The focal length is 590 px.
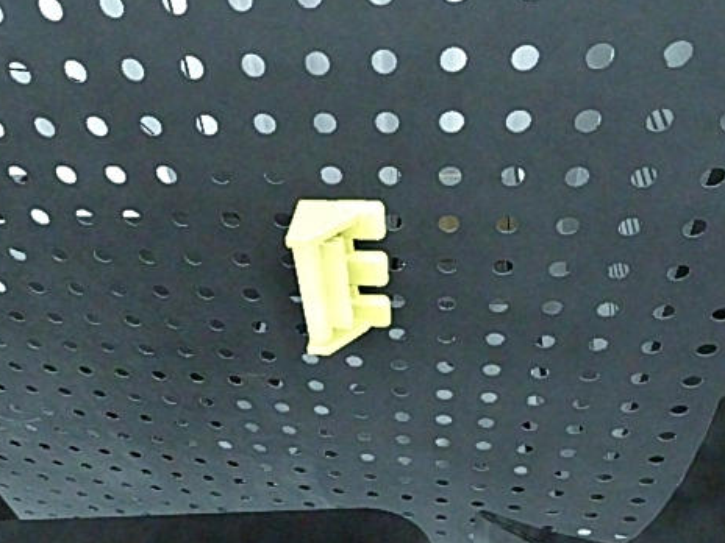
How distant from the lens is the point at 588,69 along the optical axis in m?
0.130

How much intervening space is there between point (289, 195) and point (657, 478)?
0.606ft

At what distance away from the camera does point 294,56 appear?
0.446 ft

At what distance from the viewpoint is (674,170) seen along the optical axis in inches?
5.70

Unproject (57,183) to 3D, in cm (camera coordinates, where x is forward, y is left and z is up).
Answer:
(17.2, 9.1, 2.7)

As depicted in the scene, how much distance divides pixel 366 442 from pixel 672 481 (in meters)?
0.121

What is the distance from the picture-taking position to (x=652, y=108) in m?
0.134

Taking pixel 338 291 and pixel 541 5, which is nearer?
pixel 541 5

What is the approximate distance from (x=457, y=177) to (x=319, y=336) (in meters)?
0.528

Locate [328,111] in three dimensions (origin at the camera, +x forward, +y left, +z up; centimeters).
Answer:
(14.5, 0.8, 4.0)

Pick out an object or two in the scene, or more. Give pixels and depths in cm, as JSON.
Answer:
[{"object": "yellow clip", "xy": [328, 295], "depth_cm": 17.4}]

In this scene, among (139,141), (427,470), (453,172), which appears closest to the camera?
(139,141)

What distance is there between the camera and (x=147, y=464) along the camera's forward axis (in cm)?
28.8

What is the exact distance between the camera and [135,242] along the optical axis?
0.185 meters

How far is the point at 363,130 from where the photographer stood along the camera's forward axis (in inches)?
5.80

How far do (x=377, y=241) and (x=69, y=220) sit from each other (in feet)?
0.320

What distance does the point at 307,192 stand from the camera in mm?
163

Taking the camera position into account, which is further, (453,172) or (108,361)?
(453,172)
